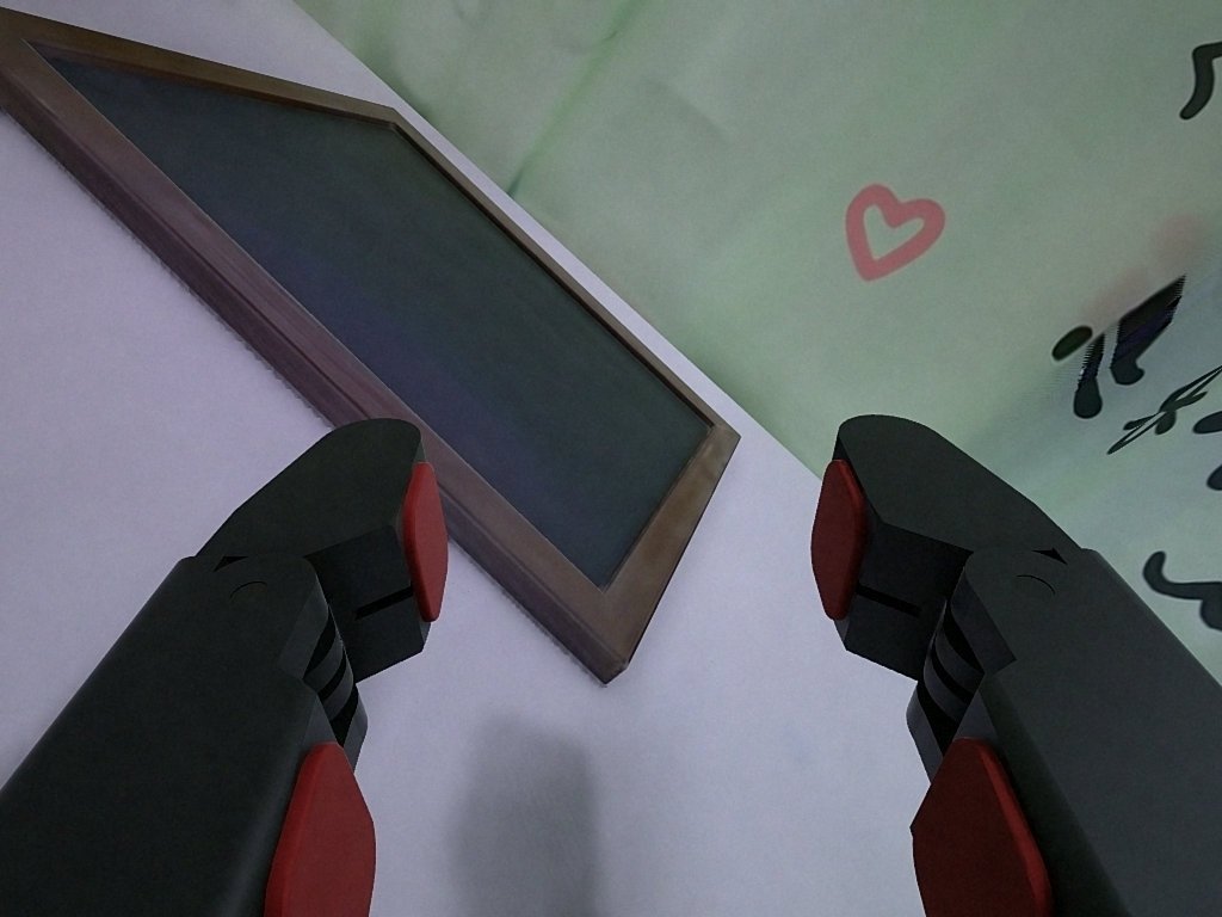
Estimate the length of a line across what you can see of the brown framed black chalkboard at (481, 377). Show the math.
Real size ~ 40.2 cm
Edge pixels: (129, 39), (677, 565)
Size in the image = sqrt((677 - 129)**2 + (565 - 39)**2) = 760 px
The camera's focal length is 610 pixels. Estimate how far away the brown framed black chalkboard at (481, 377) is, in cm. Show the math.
Distance from the camera = focal length * real size / size in the image = 610 * 40.2 / 760 = 32.3 cm
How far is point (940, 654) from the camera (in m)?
0.114
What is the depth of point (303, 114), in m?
0.409
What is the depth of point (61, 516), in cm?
16.8
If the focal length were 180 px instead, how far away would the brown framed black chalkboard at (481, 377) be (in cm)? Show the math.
Distance from the camera = focal length * real size / size in the image = 180 * 40.2 / 760 = 9.5 cm
